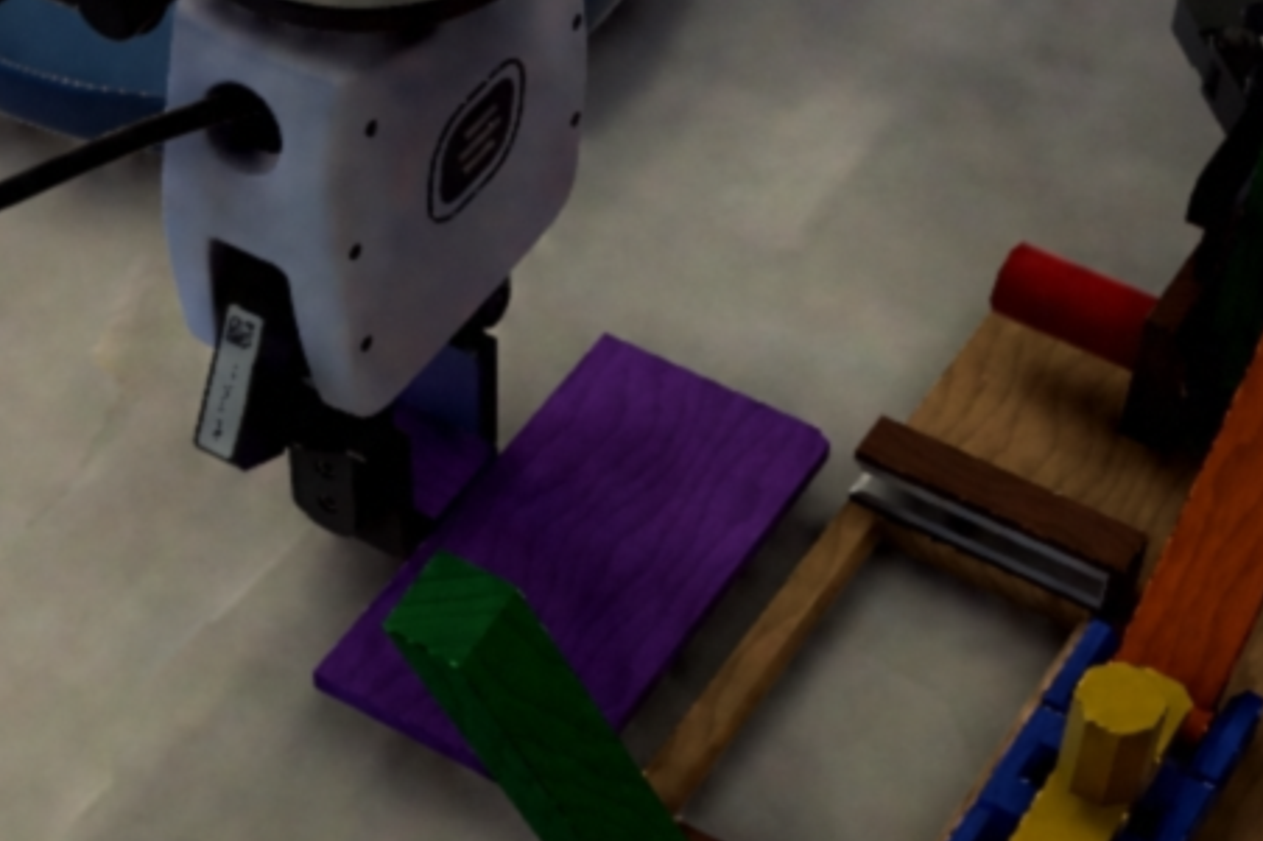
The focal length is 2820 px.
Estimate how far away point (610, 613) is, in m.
0.65
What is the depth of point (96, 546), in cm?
69.0
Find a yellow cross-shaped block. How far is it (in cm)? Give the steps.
Position in the image: (1113, 733)
Endpoints: (1057, 760), (1137, 807)
Size in pixels = sqrt((1137 - 1057)**2 + (807 - 760)**2) = 93 px
True size ~ 1.9 cm
Depth = focal length * true size / size in pixels = 2820 * 1.9 / 93 = 57.6 cm
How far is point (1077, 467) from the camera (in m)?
0.69
